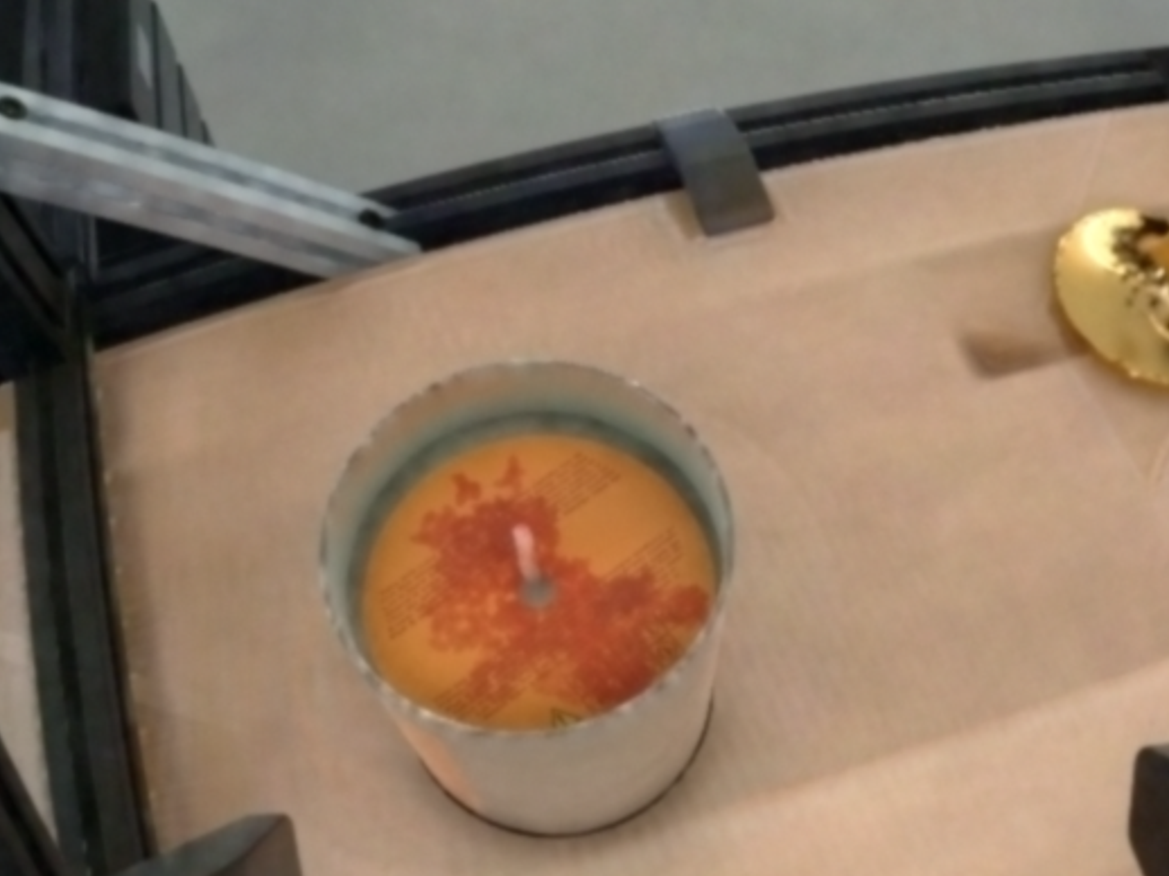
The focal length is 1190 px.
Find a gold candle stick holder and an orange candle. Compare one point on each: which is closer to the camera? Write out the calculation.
Gold candle stick holder: pixel (1118, 305), depth ≈ 32.4 cm
Orange candle: pixel (497, 771), depth ≈ 22.3 cm
Compare the depths: 22.3 < 32.4
Closer to the camera: orange candle
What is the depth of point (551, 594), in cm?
23.0
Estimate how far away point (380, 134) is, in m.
1.46
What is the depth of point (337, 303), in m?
0.34
